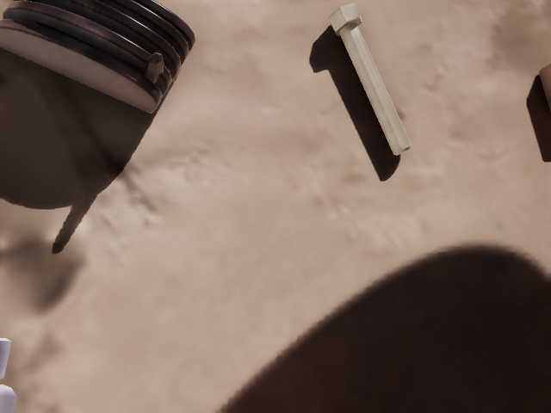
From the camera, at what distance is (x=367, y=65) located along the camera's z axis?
240 millimetres

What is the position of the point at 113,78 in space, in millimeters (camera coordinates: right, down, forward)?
(-66, -52, 193)

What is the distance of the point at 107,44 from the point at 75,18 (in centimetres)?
1.4

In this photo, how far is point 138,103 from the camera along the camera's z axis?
21.1cm

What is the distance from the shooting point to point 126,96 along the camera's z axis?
20.8cm

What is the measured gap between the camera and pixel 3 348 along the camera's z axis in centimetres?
17.5

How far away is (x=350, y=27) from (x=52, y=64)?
142 millimetres

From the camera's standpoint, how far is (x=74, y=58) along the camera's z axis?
188mm

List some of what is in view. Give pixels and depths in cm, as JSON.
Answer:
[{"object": "bolt", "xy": [348, 31], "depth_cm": 24.2}]

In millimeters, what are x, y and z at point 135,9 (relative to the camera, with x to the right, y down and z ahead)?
(-54, -77, 186)

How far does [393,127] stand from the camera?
0.237 m

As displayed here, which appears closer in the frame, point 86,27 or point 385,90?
point 86,27

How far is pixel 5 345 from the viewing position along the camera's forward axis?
17.6 centimetres

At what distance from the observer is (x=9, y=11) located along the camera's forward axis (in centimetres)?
18.8

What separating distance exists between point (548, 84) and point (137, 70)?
22.7 cm

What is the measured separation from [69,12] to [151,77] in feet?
0.122

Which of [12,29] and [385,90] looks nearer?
[12,29]
